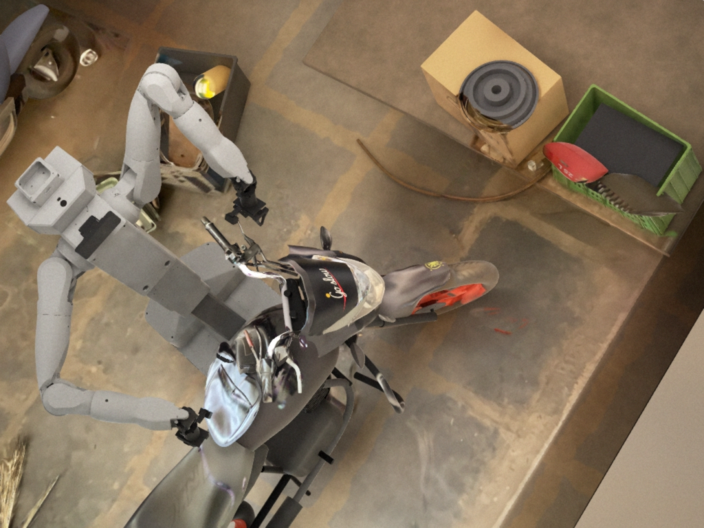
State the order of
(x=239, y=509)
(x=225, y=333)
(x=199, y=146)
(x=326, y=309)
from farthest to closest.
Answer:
1. (x=225, y=333)
2. (x=239, y=509)
3. (x=326, y=309)
4. (x=199, y=146)

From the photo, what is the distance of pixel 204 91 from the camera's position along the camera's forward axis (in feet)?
16.525

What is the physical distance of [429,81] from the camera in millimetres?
4727

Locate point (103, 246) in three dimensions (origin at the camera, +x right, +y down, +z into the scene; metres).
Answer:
(-0.829, -0.058, 3.395)

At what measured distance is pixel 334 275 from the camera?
3.662m

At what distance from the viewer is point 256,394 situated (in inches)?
146.24

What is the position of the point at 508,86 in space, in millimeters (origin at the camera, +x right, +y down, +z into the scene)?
(675, -767, 4390)

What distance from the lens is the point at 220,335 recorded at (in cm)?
469.1

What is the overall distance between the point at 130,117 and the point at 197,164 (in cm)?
164.2

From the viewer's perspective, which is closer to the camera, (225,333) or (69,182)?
(69,182)

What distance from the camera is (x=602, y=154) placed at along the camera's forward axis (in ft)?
14.423

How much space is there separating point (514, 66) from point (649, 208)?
861 millimetres

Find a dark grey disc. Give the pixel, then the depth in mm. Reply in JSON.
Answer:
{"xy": [482, 106], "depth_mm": 4436}

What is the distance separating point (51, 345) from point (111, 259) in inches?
14.06

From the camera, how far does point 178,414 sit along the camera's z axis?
346.6 centimetres

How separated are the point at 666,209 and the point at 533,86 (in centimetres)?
77.7

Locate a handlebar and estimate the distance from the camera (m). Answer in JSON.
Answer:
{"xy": [281, 344], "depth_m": 3.620}

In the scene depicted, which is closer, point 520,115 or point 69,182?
point 69,182

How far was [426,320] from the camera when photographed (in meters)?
4.318
